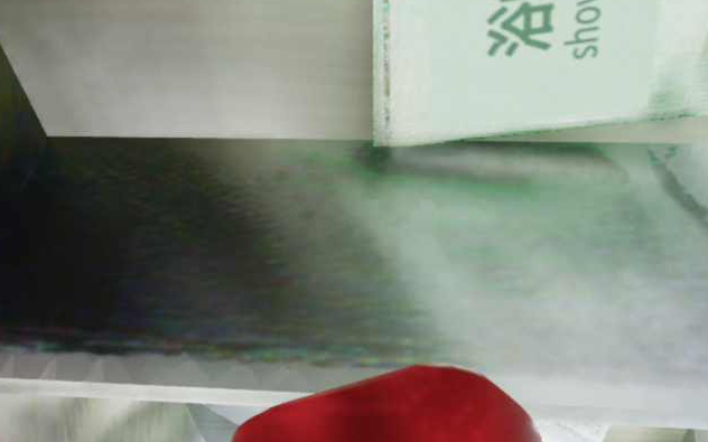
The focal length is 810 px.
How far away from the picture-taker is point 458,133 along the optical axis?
209 mm

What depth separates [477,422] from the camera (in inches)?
3.34

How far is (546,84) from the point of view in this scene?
193 mm

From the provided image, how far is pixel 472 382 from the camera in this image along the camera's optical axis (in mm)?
88

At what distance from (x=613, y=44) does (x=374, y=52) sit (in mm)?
56

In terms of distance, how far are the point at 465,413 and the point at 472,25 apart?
119 millimetres

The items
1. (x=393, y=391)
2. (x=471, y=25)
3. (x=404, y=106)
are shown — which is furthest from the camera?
(x=404, y=106)

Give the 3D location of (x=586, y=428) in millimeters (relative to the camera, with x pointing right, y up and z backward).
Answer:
(91, -81, -314)

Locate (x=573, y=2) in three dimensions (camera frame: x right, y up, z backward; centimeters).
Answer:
(4.8, 4.8, -17.6)

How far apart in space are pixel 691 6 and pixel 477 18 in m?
0.05

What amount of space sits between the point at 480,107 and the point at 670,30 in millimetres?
48

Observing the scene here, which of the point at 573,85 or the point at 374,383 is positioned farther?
the point at 573,85

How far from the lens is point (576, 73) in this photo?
189 mm

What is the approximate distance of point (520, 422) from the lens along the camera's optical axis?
9.2 centimetres

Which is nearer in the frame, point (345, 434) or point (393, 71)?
point (345, 434)

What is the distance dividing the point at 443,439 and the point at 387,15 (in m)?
0.13

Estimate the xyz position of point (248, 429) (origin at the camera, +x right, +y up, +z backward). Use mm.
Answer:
(-13, -26, -102)

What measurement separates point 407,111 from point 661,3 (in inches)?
2.57

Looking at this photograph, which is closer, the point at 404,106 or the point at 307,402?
the point at 307,402

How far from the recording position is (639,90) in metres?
0.19

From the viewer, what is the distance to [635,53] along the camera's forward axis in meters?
0.18

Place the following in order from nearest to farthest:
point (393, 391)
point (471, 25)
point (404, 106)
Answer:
point (393, 391) < point (471, 25) < point (404, 106)

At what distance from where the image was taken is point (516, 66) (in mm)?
190
